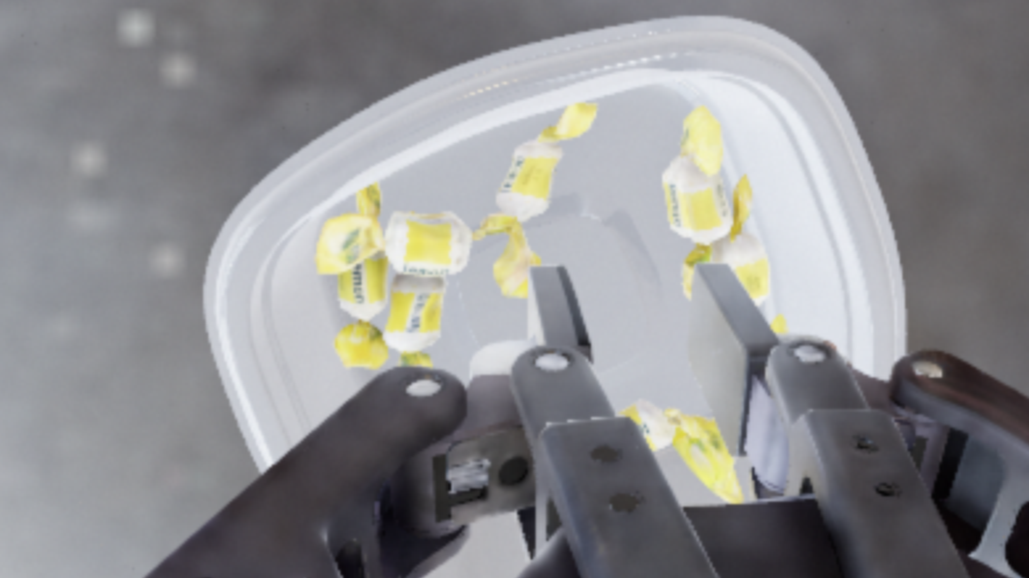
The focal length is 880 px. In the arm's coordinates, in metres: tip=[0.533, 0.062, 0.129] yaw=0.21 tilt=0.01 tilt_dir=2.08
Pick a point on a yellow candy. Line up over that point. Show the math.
Yellow candy: pixel (700, 178)
Going straight down, the gripper lands at: (576, 180)
Gap right in the picture ≈ 0.033 m
Gap up in the picture ≈ 0.005 m
Picture right, in the arm's axes = (cos(yaw), sin(yaw)) = (cos(0.21), sin(0.21)) = (0.978, 0.208)
Picture up, in the arm's axes = (-sin(yaw), cos(yaw)) = (-0.208, 0.978)
Move = gap right * picture right + gap up * picture up = 0.033 * (0.978, 0.208) + 0.005 * (-0.208, 0.978) = (0.031, 0.012) m
Target = tip + move = (0.533, 0.062) + (0.031, 0.012) = (0.564, 0.074) m
Distance to move = sqrt(0.031^2 + 0.012^2) = 0.033 m
Lined up before the move (within 0.02 m)? 0.033 >= 0.02, so no
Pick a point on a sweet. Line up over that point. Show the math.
Sweet: pixel (431, 246)
Going straight down, the gripper lands at: (576, 180)
Gap right in the picture ≈ -0.041 m
Gap up in the picture ≈ -0.012 m
Picture right, in the arm's axes = (cos(yaw), sin(yaw)) = (cos(0.21), sin(0.21)) = (0.978, 0.208)
Picture up, in the arm's axes = (-sin(yaw), cos(yaw)) = (-0.208, 0.978)
Move = gap right * picture right + gap up * picture up = -0.041 * (0.978, 0.208) + (-0.012) * (-0.208, 0.978) = (-0.038, -0.020) m
Target = tip + move = (0.533, 0.062) + (-0.038, -0.020) = (0.495, 0.042) m
Distance to move = sqrt((-0.038)^2 + (-0.020)^2) = 0.043 m
Lined up before the move (within 0.02 m)? 0.043 >= 0.02, so no
